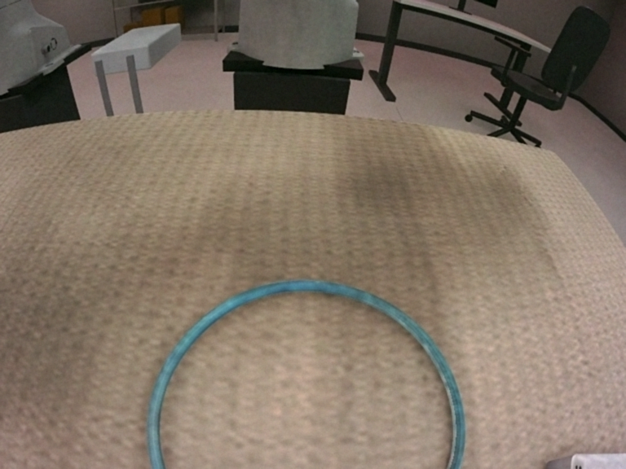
- Quick check: how far is the surface at [155, 409] from the light blue ring seen at [448, 374]? Use mm.
= 121
- distance from camera to the light blue ring seen at [448, 374]? Use mm.
= 121
- The surface at [334, 93] vs the surface at [155, 409]: is the first one nearer the camera?
= nope
